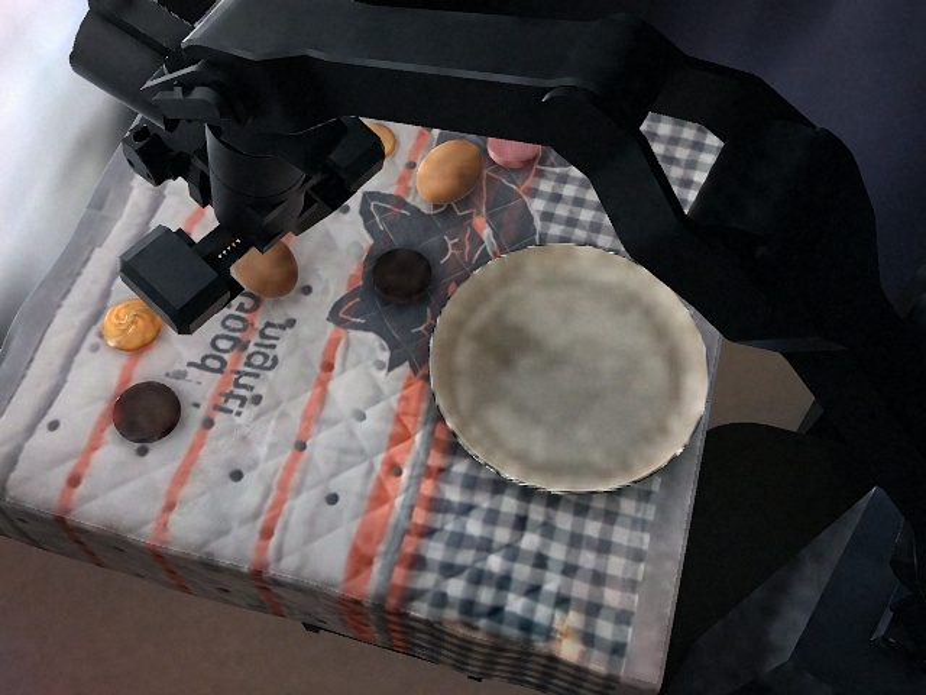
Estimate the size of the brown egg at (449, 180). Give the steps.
Actual span ≈ 4.8 cm
Edges: (449, 140), (449, 204)
Span in the image = 204 - 140 = 64 px
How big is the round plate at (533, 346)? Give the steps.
Actual span ≈ 19.7 cm
Edges: (428, 369), (708, 369)
Span in the image = 708 - 428 = 280 px
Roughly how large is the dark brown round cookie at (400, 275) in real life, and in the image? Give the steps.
Actual span ≈ 4.5 cm
Edges: (372, 275), (432, 275)
Span in the image = 432 - 372 = 60 px
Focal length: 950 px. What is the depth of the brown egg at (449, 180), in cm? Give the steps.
Depth = focal length · actual span / span in the image = 950 · 4.8 / 64 = 71.2 cm
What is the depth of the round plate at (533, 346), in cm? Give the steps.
Depth = focal length · actual span / span in the image = 950 · 19.7 / 280 = 66.8 cm
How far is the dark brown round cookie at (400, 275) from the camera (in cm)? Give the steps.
Depth = focal length · actual span / span in the image = 950 · 4.5 / 60 = 71.2 cm
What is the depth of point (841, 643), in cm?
60.1
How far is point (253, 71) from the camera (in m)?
0.428
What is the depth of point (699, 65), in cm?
37.1
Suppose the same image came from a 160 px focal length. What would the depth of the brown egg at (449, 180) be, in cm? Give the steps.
Depth = focal length · actual span / span in the image = 160 · 4.8 / 64 = 12.0 cm
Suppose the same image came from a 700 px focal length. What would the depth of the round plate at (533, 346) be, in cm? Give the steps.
Depth = focal length · actual span / span in the image = 700 · 19.7 / 280 = 49.2 cm
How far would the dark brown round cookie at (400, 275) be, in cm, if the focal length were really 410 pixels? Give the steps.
Depth = focal length · actual span / span in the image = 410 · 4.5 / 60 = 30.8 cm
